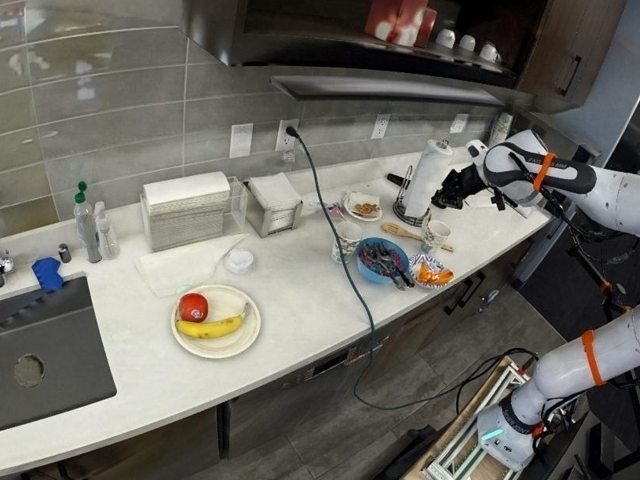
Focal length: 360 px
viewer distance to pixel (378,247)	117.7 centimetres
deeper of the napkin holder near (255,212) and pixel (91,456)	the napkin holder near (255,212)
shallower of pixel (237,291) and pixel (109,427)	pixel (109,427)
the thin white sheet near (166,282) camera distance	93.0 centimetres
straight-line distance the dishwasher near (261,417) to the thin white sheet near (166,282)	51.6 centimetres
